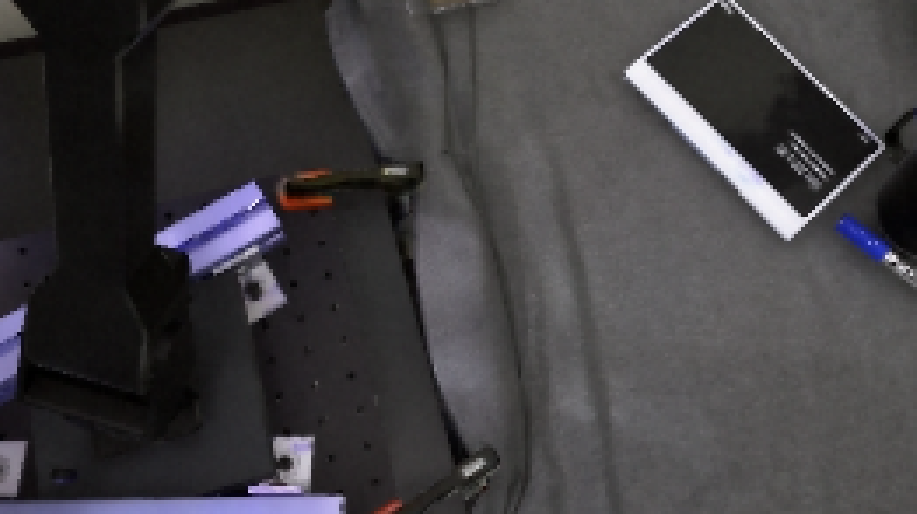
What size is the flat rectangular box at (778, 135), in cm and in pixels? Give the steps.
Real size ≈ 19.2 cm
Opposite edges: (675, 29), (836, 194)
Size in pixels = √((836 − 675)² + (194 − 29)²) = 231 px
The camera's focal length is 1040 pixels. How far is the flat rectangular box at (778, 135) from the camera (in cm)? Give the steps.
Distance = focal length × real size ÷ size in pixels = 1040 × 19.2 ÷ 231 = 86.4 cm
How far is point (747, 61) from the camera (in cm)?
88.5
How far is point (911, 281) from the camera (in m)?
0.83
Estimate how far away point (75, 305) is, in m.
0.56
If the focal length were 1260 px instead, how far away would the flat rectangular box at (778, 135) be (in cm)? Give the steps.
Distance = focal length × real size ÷ size in pixels = 1260 × 19.2 ÷ 231 = 104.7 cm
